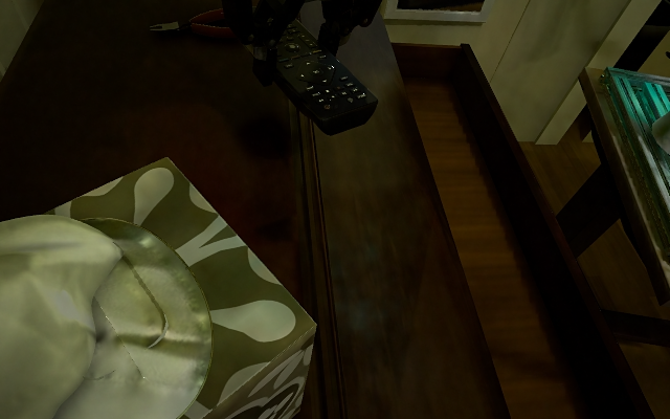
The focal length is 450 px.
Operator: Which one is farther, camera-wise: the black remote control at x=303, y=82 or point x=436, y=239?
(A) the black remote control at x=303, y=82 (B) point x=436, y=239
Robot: (B) point x=436, y=239
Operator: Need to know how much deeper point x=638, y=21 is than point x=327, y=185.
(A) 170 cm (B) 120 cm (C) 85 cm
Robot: (B) 120 cm
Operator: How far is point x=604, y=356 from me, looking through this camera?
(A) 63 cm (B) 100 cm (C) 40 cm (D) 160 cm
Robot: (A) 63 cm
